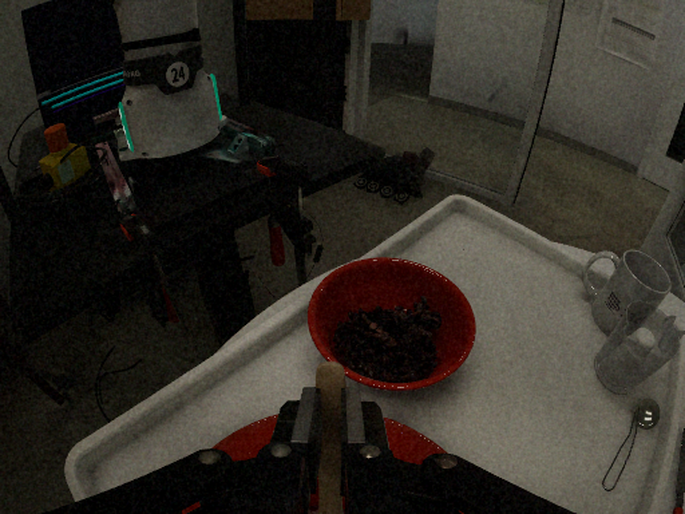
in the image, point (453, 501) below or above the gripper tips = below
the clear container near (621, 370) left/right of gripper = right
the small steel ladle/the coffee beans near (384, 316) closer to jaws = the coffee beans
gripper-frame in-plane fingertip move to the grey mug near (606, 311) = 13.6 inches right / 1.6 inches down
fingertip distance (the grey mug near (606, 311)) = 16.6 inches
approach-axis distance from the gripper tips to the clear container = 6.1 inches
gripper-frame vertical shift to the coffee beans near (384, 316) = 1.2 inches down
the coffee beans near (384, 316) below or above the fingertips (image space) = above
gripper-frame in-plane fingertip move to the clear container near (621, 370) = 12.0 inches right / 3.3 inches down
